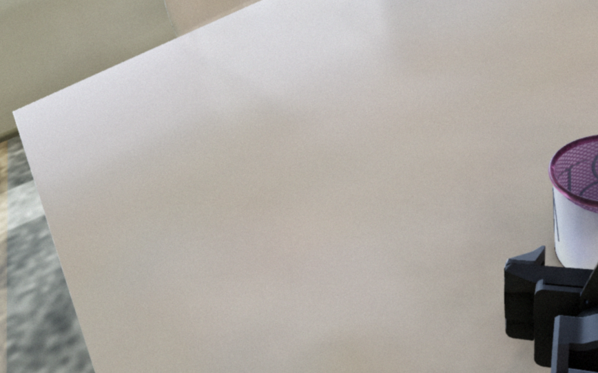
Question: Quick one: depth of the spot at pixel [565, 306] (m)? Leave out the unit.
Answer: 0.40

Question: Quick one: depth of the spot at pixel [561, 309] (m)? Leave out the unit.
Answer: 0.40

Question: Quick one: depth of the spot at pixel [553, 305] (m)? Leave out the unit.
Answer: 0.40

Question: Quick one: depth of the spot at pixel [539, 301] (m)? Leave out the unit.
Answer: 0.41

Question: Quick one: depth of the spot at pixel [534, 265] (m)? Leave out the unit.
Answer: 0.43

